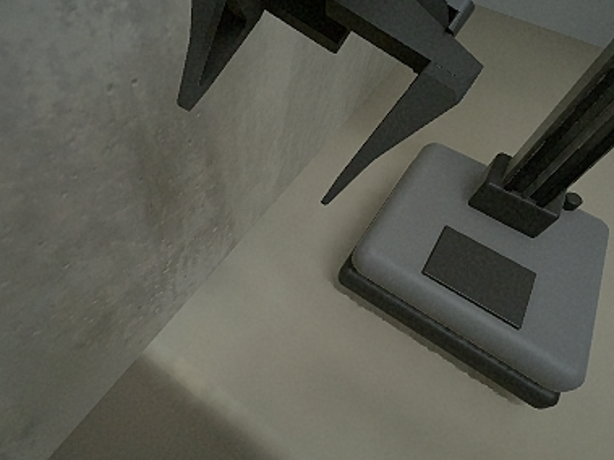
The z-distance from the camera to the spot at 535,114 is 61.2 in.
Between the spot at 464,123 and the spot at 350,392, the lens is nearest to the spot at 350,392.
The depth of the spot at 465,196 exceeds that of the spot at 247,52 by 15.2 in.
Relative to the camera, the spot at 240,329 sits at a depth of 34.3 in.
As far as I can tell, the spot at 596,295 is 34.1 in from the camera.
